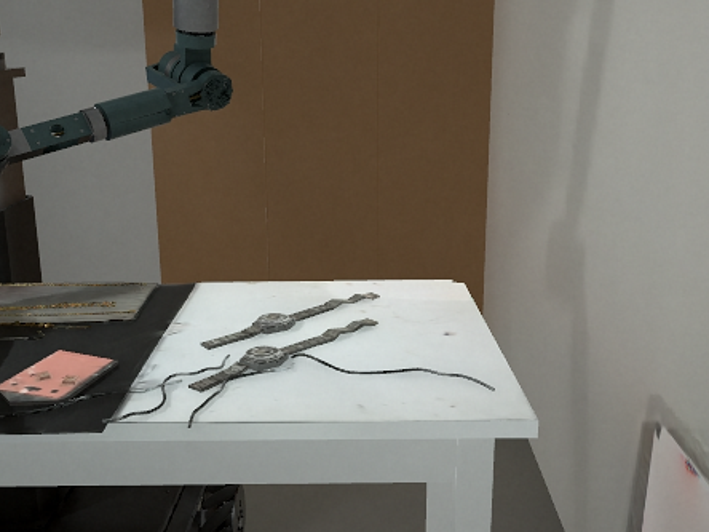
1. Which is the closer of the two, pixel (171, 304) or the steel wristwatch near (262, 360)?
It's the steel wristwatch near (262, 360).
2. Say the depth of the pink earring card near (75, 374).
Looks like 0.853 meters.
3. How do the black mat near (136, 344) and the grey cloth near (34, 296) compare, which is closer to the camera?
The black mat.
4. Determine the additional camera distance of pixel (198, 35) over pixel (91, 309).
Looks like 0.254 meters.
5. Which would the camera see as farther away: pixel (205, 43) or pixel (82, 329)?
Looks like pixel (205, 43).
